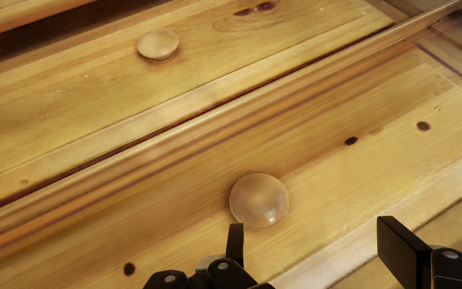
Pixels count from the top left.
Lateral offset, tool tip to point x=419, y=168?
Right: 11.5 cm.

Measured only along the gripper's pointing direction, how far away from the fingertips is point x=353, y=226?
7.6 cm.

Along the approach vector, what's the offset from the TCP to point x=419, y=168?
10.9 cm.

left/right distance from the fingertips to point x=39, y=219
Left: 21.1 cm.

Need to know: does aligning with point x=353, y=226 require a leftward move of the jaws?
No.

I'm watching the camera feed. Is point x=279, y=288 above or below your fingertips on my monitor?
Below.

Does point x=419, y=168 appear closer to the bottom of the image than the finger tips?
No.

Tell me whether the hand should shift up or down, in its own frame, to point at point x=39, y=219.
Down.

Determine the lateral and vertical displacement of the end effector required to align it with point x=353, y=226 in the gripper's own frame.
Right: 5.1 cm and down: 3.0 cm.

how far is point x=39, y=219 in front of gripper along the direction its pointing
9.3 cm.

